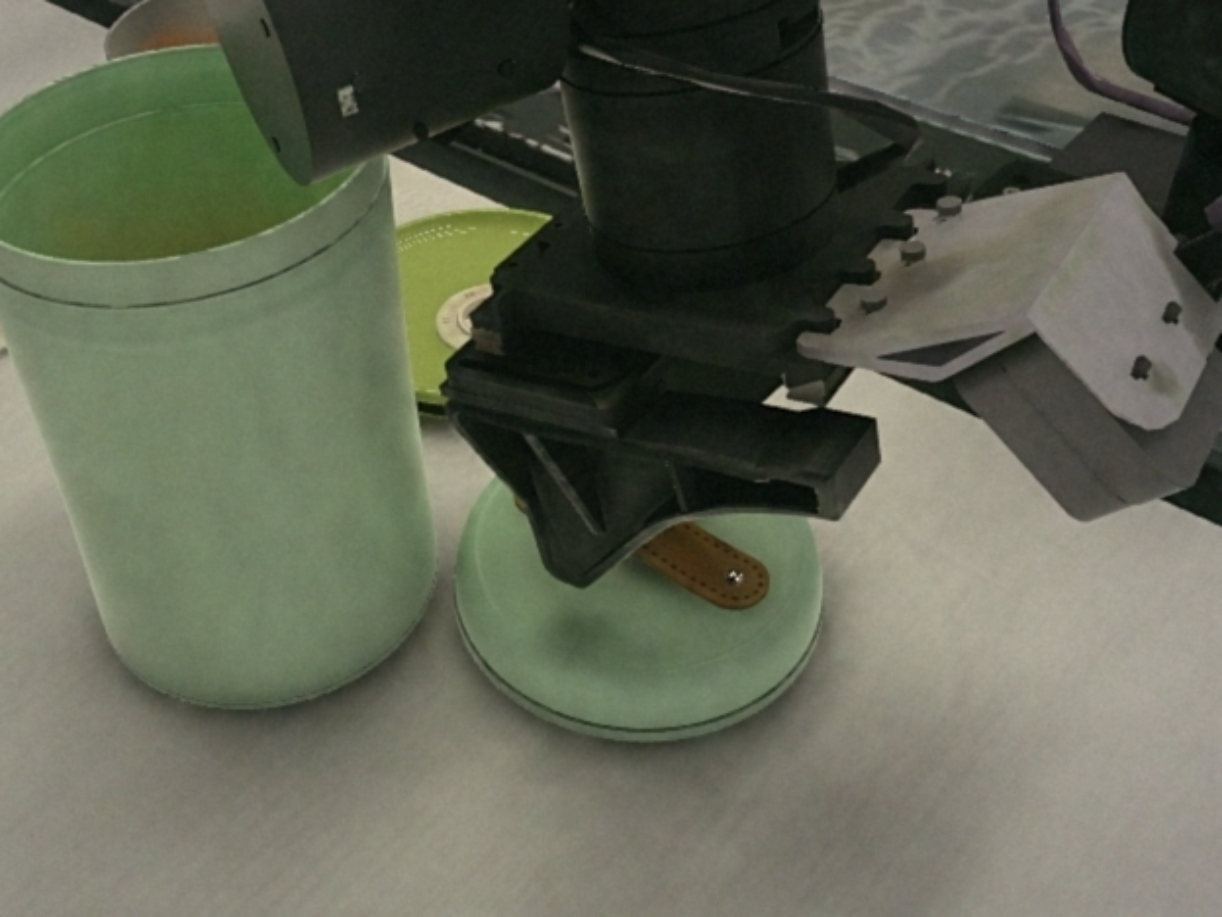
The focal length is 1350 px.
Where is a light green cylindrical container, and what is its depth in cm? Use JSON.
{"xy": [159, 363], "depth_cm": 30.7}
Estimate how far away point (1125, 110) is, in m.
0.60
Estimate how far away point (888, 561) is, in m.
0.42
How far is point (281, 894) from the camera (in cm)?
34.5
